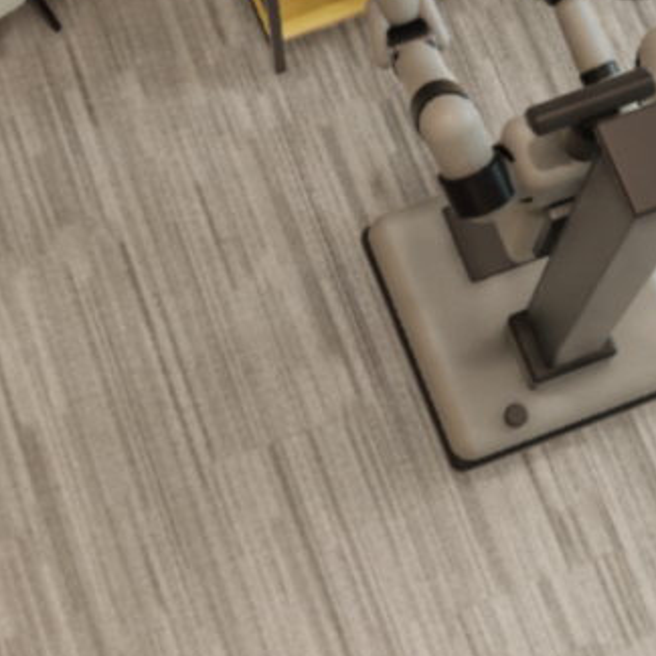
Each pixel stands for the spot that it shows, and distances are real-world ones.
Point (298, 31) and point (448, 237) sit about 0.53 m from each other.
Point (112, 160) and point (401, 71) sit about 1.00 m from each other.
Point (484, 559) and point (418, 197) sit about 0.70 m from each other.
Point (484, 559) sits 3.19 m from the camera.
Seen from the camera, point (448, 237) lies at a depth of 3.12 m.
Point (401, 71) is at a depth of 2.51 m.
